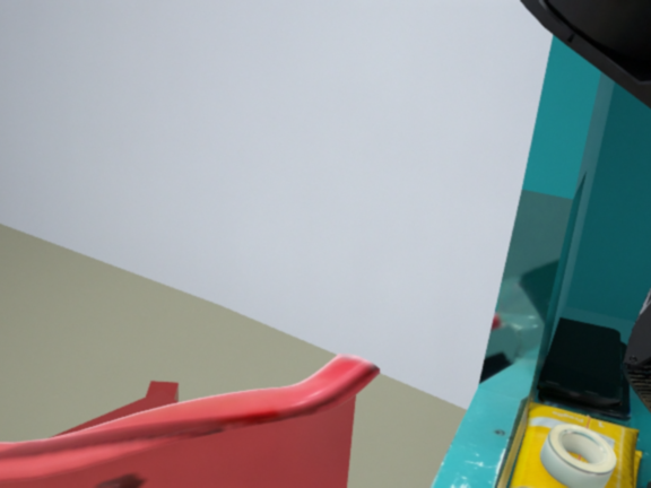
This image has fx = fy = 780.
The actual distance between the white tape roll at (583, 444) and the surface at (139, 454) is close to 321 millimeters.
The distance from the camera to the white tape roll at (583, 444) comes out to 561 millimeters.
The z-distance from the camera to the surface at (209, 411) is 553 millimeters.
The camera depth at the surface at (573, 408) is 657 millimeters.
